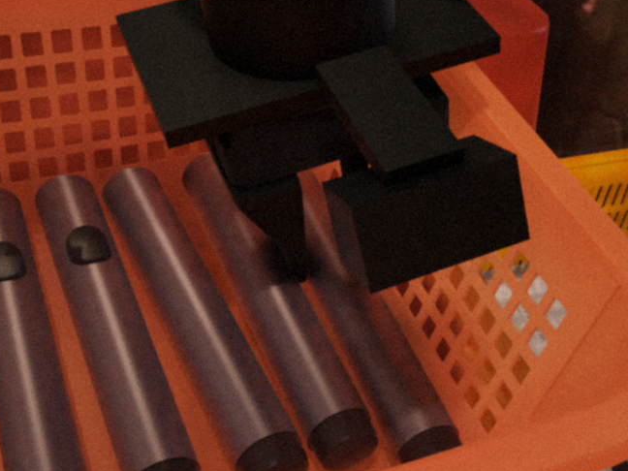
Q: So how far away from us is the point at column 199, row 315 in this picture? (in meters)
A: 0.326
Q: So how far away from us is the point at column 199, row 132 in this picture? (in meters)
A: 0.269
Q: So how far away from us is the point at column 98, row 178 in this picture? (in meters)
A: 0.382
